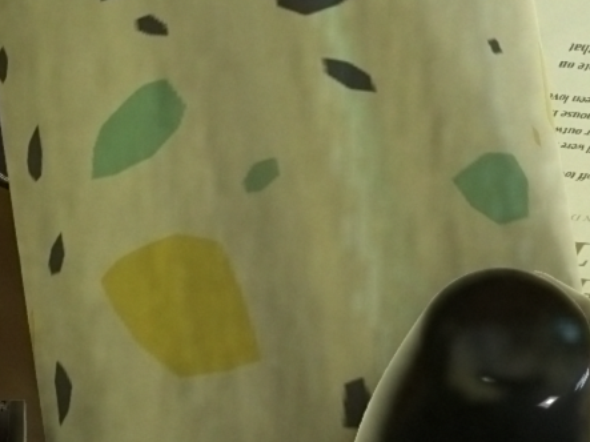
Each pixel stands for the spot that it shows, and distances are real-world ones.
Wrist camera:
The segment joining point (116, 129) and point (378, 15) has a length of 3.1 centimeters.
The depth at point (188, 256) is 13.6 centimeters.
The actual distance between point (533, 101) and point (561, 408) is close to 8.1 centimeters.
